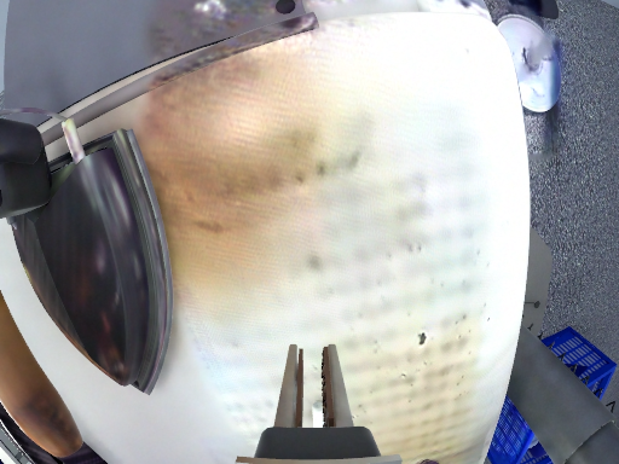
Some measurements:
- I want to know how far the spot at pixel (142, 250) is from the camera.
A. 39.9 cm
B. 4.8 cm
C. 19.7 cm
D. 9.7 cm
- C
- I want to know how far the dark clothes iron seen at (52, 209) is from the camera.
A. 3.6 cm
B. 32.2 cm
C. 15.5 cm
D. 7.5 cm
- C
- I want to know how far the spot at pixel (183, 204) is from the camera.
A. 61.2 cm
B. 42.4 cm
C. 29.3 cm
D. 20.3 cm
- D
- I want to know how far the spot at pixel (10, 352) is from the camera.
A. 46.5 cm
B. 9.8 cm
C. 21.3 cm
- B
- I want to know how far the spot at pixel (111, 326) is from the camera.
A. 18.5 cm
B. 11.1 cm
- A
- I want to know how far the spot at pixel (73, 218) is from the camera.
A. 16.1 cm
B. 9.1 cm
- A
